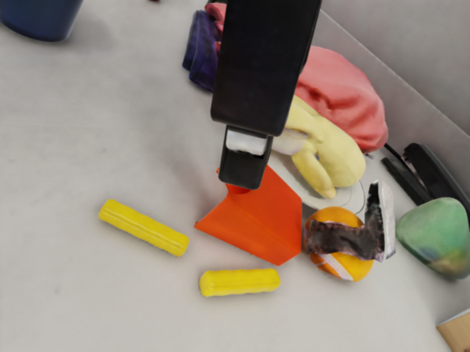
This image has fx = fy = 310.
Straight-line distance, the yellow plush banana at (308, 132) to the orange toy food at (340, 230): 9.6 centimeters.
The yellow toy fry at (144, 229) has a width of 1.3 centimeters.
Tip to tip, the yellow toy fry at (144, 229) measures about 5.2 centimeters.
